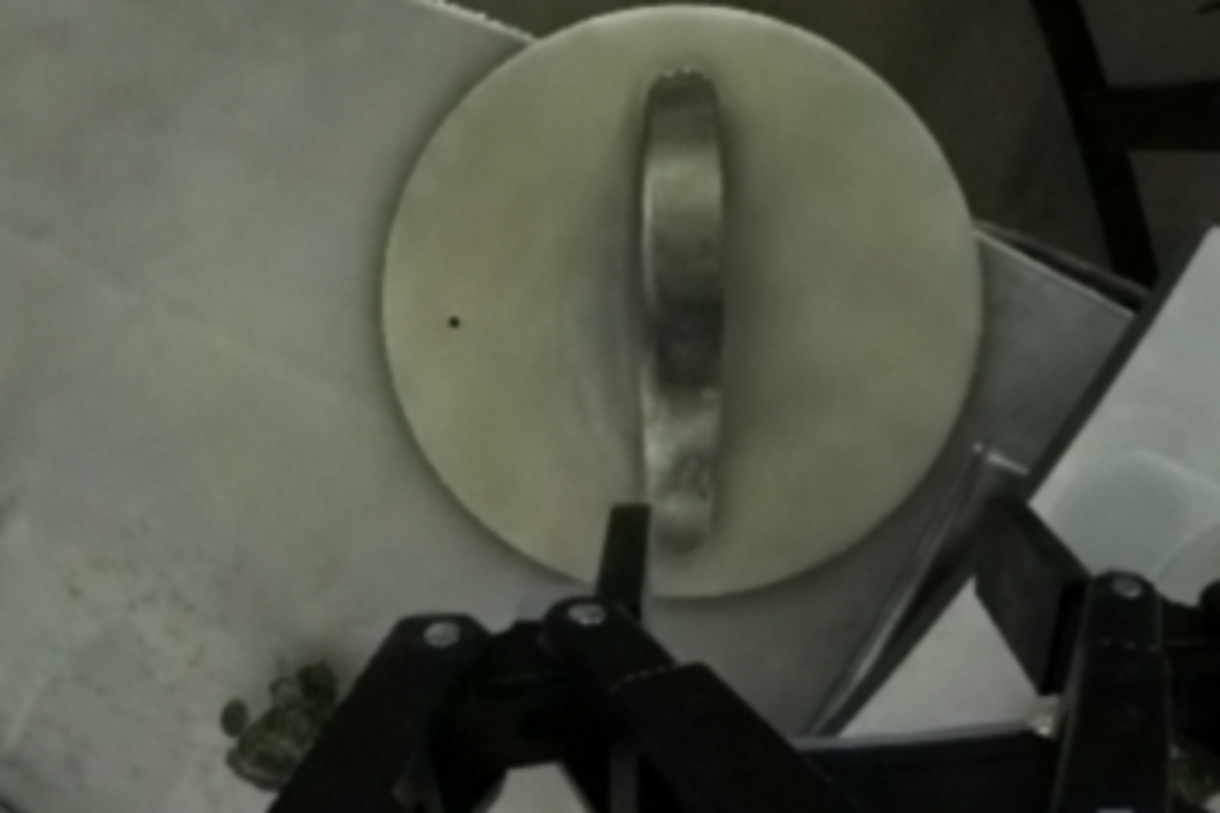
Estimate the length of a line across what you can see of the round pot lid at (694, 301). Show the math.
Real size ≈ 20.0 cm
Opposite edges: (382, 301), (981, 301)
Size in the image = 981 − 382 = 599 px
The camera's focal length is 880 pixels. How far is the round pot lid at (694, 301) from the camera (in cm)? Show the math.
Distance = focal length × real size ÷ size in the image = 880 × 20.0 ÷ 599 = 29.4 cm
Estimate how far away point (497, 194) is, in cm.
27.5
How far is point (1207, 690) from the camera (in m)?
0.11
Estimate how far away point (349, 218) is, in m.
0.29
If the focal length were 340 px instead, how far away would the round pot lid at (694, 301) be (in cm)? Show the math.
Distance = focal length × real size ÷ size in the image = 340 × 20.0 ÷ 599 = 11.4 cm
